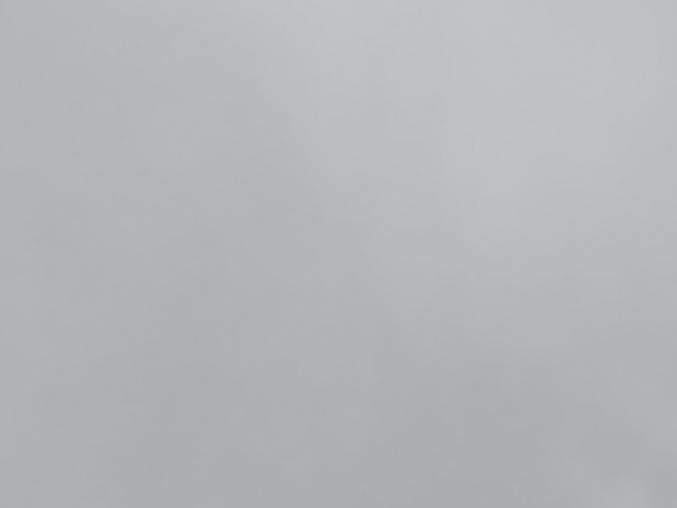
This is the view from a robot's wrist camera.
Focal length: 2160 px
(1) How far away does the spot at pixel 140,213 sit from the point where this was shot in centimeters? Digits only.
Solution: 24.6
(2) From this vantage point, how far off is the spot at pixel 420,318 in centimeters? Digits only.
Solution: 24.1
(3) The spot at pixel 63,66 — depth in centimeters? Digits only.
Solution: 24.9
